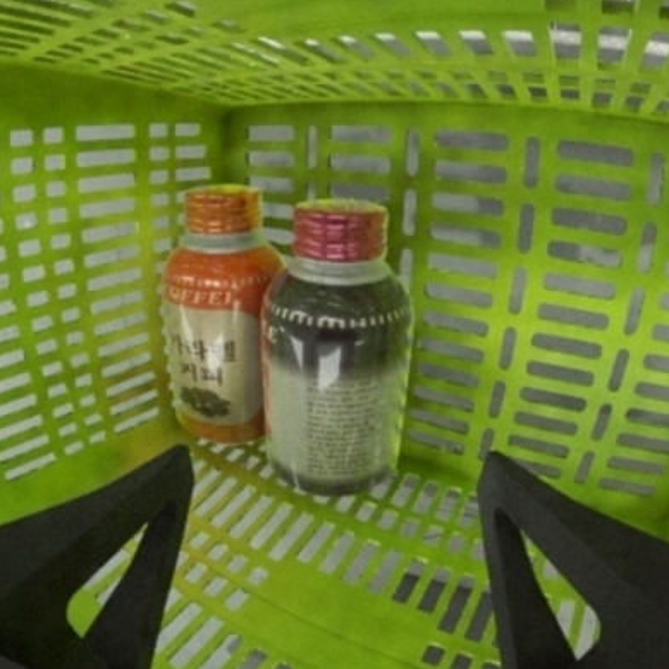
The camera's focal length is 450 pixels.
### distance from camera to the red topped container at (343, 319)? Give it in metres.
0.162 m

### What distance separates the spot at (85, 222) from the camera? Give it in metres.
0.181 m

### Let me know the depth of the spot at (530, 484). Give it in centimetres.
8.4 cm

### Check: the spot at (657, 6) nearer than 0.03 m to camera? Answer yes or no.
no

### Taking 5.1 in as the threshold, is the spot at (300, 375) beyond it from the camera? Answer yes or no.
yes

